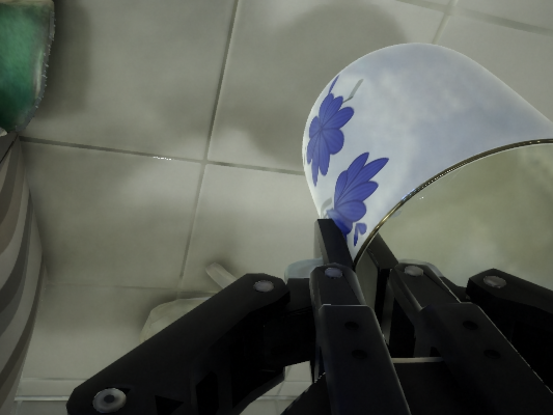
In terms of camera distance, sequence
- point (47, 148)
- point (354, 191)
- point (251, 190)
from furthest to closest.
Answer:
1. point (251, 190)
2. point (47, 148)
3. point (354, 191)

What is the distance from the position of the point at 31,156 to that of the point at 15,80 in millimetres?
53

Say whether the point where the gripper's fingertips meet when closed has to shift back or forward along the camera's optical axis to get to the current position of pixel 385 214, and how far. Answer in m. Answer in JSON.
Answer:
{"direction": "back", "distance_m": 0.042}

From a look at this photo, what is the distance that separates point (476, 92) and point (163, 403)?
0.414 feet

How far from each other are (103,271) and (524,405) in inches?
11.73

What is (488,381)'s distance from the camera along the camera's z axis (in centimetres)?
8.6

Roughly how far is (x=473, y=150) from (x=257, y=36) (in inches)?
6.24

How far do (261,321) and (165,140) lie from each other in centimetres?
18.9

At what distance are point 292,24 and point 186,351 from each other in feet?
0.66

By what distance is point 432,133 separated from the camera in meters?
0.14

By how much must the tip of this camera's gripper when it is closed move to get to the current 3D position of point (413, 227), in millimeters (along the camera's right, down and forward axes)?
(39, -4, 52)

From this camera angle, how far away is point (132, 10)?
9.34 inches

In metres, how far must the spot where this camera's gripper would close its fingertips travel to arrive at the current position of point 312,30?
0.13

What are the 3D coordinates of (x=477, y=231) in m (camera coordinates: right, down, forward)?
(0.083, 0.010, 0.211)

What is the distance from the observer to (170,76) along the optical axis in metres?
0.26

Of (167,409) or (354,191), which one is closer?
(167,409)

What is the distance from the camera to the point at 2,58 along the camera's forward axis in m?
0.23

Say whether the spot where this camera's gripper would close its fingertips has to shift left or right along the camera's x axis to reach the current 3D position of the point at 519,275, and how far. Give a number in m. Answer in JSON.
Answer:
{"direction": "right", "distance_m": 0.067}

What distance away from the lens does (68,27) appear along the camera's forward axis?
0.24 metres

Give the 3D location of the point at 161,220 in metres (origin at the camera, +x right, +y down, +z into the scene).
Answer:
(-0.074, 0.008, 0.317)

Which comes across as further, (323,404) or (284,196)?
(284,196)

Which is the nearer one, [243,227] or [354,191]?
[354,191]

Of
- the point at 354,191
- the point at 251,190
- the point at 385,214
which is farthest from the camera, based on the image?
the point at 251,190

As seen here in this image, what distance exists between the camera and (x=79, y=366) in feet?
1.28

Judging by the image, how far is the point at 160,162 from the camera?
0.29 metres

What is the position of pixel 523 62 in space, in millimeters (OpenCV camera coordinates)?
(142, -83, 295)

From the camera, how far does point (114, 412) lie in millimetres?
82
